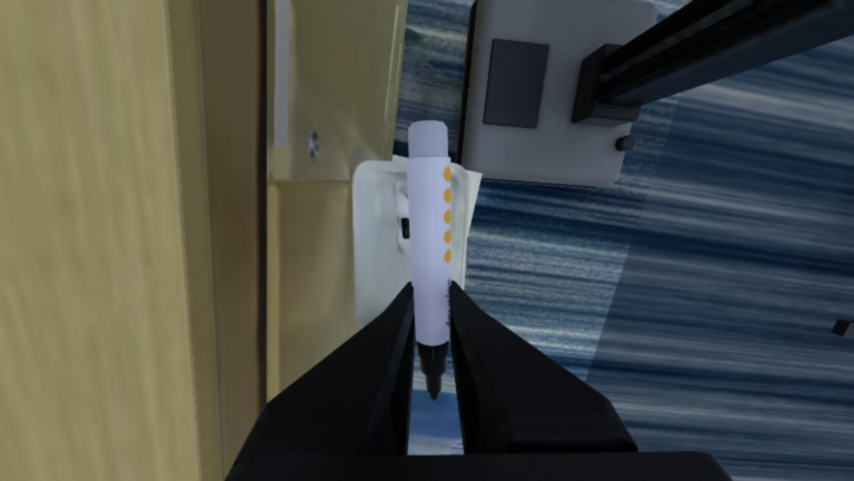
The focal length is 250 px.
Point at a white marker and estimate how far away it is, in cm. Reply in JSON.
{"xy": [421, 205], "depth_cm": 9.2}
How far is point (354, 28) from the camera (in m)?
0.26
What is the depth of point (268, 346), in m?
0.16
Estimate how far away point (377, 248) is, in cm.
42.0
